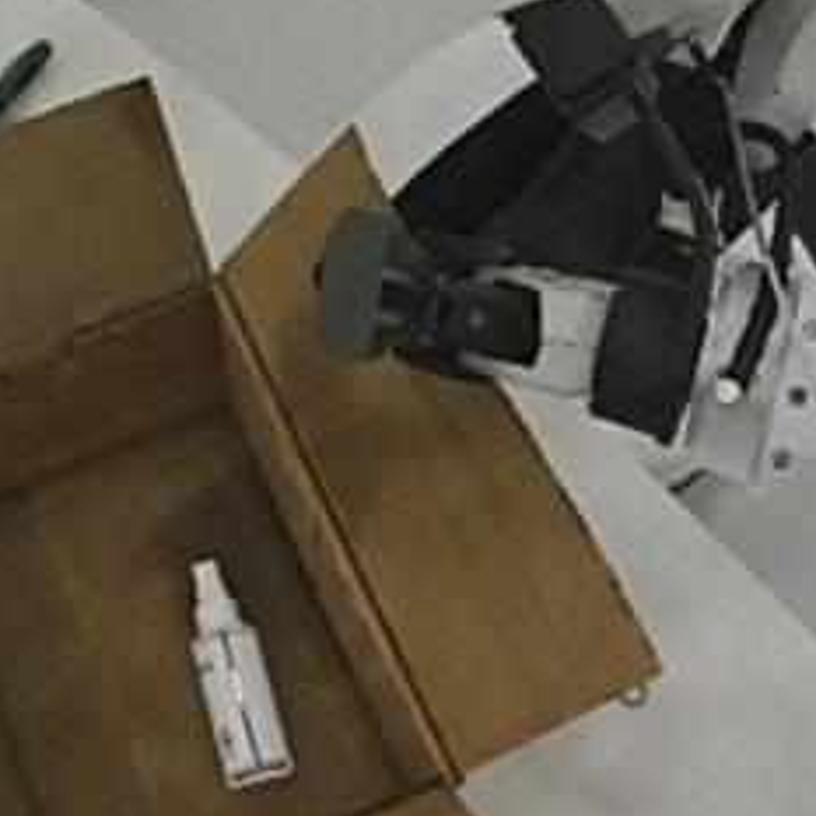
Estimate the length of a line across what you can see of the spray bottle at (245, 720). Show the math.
Physical size ≈ 9.4 cm
Endpoints: (220, 627), (261, 780)
Size in the image = sqrt((261 - 220)^2 + (780 - 627)^2) = 158 px
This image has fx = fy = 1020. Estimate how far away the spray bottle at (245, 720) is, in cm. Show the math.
Distance from the camera = focal length * physical size / size in the image = 1020 * 9.4 / 158 = 60.7 cm
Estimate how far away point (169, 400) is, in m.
0.653
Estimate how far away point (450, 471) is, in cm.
45.2
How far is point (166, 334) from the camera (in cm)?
57.4
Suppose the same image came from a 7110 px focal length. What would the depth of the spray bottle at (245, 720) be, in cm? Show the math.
Distance from the camera = focal length * physical size / size in the image = 7110 * 9.4 / 158 = 423.0 cm
